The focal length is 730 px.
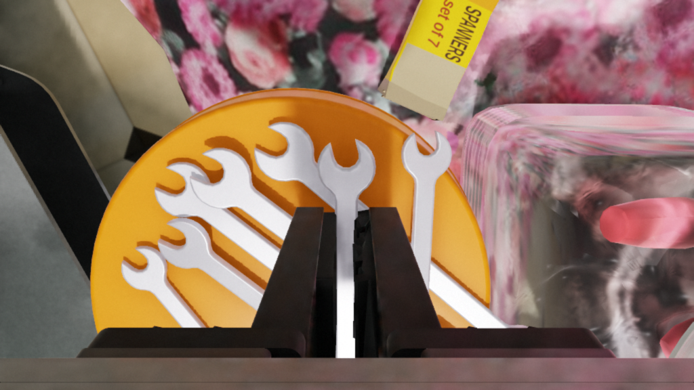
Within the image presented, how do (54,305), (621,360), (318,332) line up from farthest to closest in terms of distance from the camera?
(54,305) → (318,332) → (621,360)

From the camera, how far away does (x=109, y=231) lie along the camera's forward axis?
0.200 metres

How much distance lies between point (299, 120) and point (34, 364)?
0.122 meters

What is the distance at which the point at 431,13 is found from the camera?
1.248 ft

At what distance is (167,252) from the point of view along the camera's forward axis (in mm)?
198

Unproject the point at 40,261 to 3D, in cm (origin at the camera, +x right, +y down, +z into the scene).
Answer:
(-31.0, 6.7, 73.9)

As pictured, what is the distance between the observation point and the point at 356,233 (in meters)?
0.156

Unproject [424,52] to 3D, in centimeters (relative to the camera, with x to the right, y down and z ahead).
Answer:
(4.1, -7.5, 38.6)

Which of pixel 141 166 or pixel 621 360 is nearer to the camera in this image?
pixel 621 360

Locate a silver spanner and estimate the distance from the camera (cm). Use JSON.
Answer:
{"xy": [240, 190], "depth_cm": 19.2}

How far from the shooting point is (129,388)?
0.073 metres

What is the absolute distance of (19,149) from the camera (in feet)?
2.858

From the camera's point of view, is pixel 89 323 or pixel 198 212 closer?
pixel 198 212

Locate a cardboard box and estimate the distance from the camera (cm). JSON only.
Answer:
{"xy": [453, 25], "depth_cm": 38.2}

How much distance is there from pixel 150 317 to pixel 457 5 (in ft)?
0.811

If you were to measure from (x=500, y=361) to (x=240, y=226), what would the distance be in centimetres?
12.6

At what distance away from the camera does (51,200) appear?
886 mm

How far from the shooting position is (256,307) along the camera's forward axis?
0.657 feet

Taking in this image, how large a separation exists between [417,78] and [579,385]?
325 millimetres
